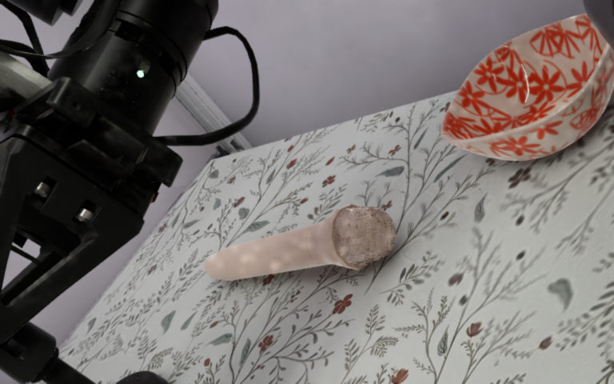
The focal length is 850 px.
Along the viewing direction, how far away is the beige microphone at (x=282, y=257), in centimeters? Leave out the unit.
70.4
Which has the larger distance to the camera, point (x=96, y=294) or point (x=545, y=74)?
point (x=96, y=294)
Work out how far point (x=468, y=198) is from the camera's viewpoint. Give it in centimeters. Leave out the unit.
64.3
